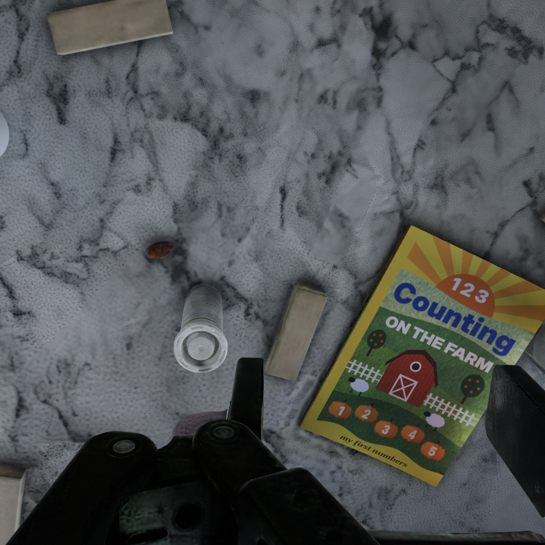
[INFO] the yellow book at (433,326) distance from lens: 470 mm
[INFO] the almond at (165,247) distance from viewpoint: 435 mm
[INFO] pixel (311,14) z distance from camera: 400 mm
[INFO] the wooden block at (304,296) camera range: 448 mm
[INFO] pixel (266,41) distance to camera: 403 mm
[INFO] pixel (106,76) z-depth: 401 mm
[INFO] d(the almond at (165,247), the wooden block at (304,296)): 110 mm
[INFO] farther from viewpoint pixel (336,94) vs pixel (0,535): pixel (0,535)
